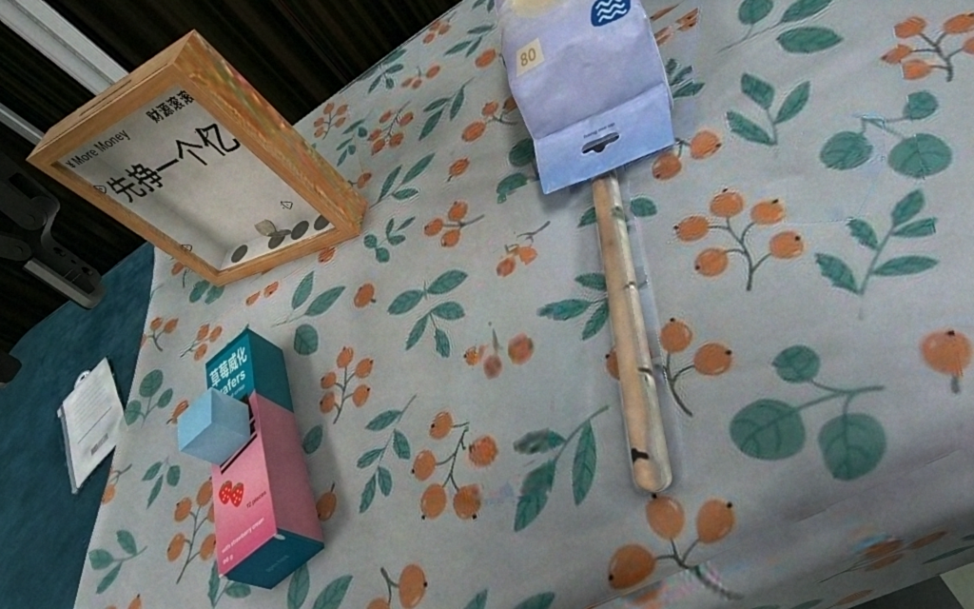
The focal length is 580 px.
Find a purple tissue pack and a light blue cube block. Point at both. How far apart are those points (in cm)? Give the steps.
Purple tissue pack: at (614, 70), depth ~ 41.1 cm
Light blue cube block: at (220, 429), depth ~ 41.6 cm
Difference in the image plane ~ 38.1 cm
Depth difference = 41.6 - 41.1 = 0.5 cm
Straight-line distance = sqrt(difference in the image plane**2 + depth difference**2) = sqrt(38.1**2 + 0.5**2) = 38.1 cm
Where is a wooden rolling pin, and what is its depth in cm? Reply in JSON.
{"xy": [625, 311], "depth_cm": 35.4}
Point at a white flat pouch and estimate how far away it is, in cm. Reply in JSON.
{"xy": [91, 441], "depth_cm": 64.0}
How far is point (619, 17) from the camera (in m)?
0.40
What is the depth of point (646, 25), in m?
0.40
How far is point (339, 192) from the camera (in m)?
0.57
